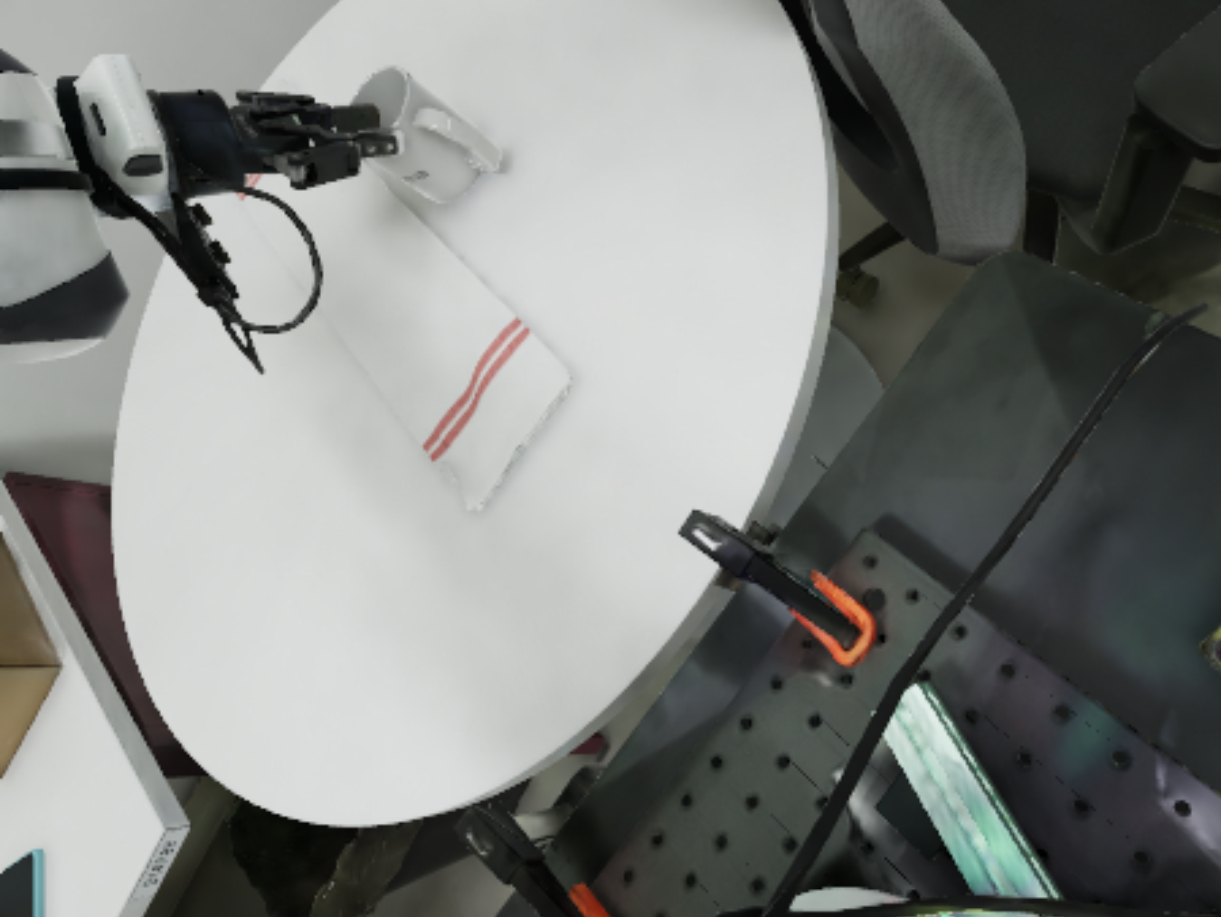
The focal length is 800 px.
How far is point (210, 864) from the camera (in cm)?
179.3
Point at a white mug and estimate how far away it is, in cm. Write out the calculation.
Location: (438, 134)
Opposite edges: (392, 173), (447, 103)
Size in pixels = √((447 − 392)² + (173 − 103)²) = 89 px
Actual size ≈ 7.8 cm
Distance from the camera = focal length × actual size ÷ size in pixels = 800 × 7.8 ÷ 89 = 70.1 cm
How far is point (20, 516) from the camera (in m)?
1.094
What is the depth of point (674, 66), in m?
0.661
